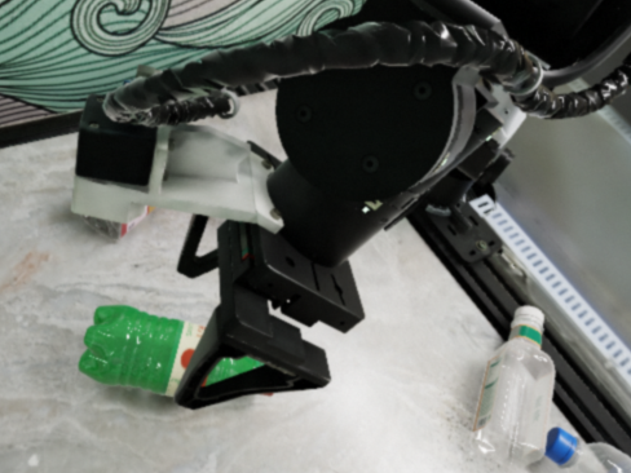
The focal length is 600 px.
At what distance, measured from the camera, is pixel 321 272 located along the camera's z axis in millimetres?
281

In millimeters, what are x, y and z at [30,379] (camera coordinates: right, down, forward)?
(-232, 116, 483)

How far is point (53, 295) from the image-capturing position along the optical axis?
1.737ft

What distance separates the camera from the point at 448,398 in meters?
0.587

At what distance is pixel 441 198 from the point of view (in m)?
0.698

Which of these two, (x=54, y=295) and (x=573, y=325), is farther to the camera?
(x=573, y=325)

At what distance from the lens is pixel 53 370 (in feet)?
1.616

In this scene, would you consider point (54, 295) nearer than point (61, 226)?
Yes

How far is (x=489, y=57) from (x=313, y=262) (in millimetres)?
156

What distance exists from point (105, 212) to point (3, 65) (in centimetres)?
46.6

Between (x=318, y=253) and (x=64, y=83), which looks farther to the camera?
(x=64, y=83)

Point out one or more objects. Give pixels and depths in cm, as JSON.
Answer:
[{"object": "clear plastic bottle", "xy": [508, 397], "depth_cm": 54.6}]

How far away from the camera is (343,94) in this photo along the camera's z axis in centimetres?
18.2

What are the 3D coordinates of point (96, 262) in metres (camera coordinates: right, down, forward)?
(-0.207, 0.025, 0.560)

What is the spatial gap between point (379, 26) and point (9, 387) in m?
0.464

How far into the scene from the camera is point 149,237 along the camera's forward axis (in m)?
0.593

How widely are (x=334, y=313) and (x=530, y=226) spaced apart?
0.561m

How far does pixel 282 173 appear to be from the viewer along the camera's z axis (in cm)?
28.0
